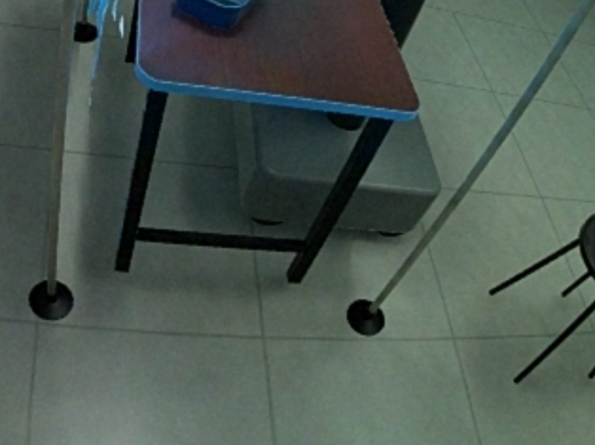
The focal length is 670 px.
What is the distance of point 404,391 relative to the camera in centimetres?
184.2

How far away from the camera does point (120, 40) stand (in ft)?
7.719

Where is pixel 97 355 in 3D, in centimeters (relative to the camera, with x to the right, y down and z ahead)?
(-49.5, 34.2, 162.3)

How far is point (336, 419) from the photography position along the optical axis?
172.7 centimetres

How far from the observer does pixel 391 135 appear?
2085 mm

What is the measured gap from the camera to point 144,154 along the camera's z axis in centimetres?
142.2

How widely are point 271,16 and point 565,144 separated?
1.869 m

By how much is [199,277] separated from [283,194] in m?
0.330

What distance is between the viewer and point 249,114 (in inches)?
78.61

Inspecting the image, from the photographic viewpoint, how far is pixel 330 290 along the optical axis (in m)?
1.973

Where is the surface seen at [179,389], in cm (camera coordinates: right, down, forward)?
(-28.9, 42.3, 164.2)

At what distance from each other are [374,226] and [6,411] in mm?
1192

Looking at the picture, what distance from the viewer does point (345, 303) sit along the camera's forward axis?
196.1 centimetres

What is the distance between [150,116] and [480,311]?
127.5 centimetres

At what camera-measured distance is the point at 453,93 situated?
278.3 cm

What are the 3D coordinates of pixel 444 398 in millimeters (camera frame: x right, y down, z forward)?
(425, 507, 1865)

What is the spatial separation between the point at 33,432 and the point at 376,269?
3.654ft

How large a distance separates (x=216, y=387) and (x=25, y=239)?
0.660 metres
